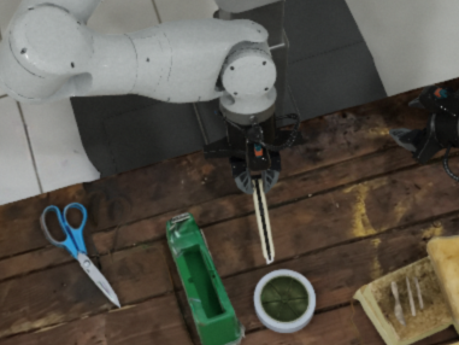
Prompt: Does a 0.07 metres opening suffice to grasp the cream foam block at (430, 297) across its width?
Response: Nope.

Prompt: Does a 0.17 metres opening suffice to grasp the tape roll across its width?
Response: Yep.

